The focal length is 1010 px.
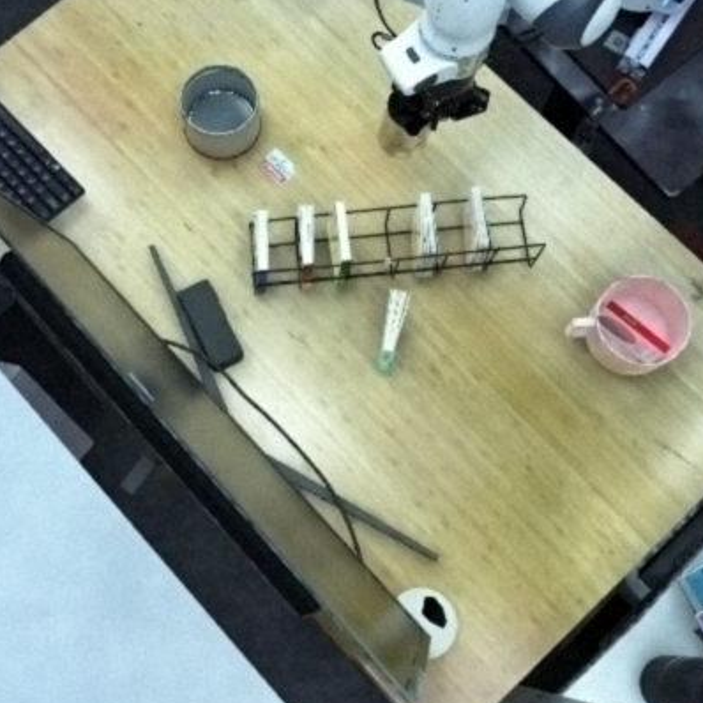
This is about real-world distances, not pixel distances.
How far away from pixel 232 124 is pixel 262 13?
210 millimetres

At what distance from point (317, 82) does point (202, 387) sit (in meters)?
0.537

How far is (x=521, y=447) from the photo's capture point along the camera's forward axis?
142.1 centimetres

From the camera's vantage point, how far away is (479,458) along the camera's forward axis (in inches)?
55.65

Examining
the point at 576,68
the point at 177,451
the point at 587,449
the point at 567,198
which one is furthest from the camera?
the point at 576,68

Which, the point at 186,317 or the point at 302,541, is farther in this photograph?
the point at 186,317

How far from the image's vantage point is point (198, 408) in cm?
114.2

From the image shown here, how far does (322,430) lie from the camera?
141.2 cm

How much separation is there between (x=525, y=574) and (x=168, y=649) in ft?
1.582

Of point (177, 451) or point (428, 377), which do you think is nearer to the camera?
point (177, 451)

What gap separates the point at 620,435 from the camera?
143.3 cm

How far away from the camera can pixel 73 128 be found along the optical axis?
4.983 ft

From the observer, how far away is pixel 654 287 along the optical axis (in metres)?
1.425

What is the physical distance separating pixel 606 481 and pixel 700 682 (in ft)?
0.975

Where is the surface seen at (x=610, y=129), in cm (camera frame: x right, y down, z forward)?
(40.3, -34.6, 162.2)

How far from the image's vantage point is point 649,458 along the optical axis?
1426mm

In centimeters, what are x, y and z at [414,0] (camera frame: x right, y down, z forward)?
(7.6, -43.2, 126.0)
